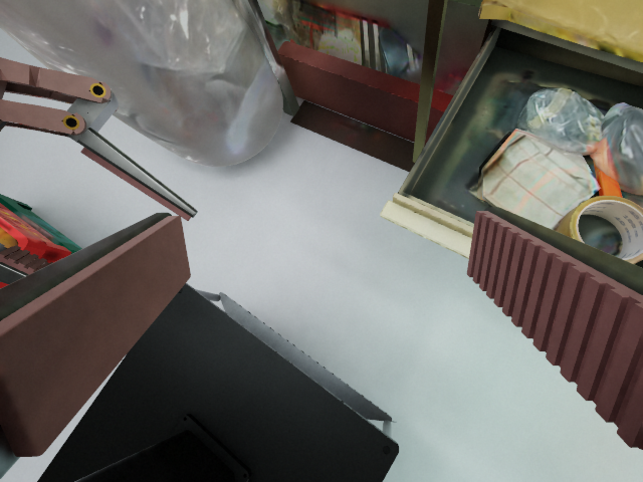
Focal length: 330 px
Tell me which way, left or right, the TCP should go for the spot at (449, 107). Right
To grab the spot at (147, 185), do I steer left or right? Left
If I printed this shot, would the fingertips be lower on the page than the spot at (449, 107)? Yes
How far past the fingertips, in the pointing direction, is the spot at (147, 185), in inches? 2.4 in
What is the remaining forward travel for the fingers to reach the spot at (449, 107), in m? 0.403 m
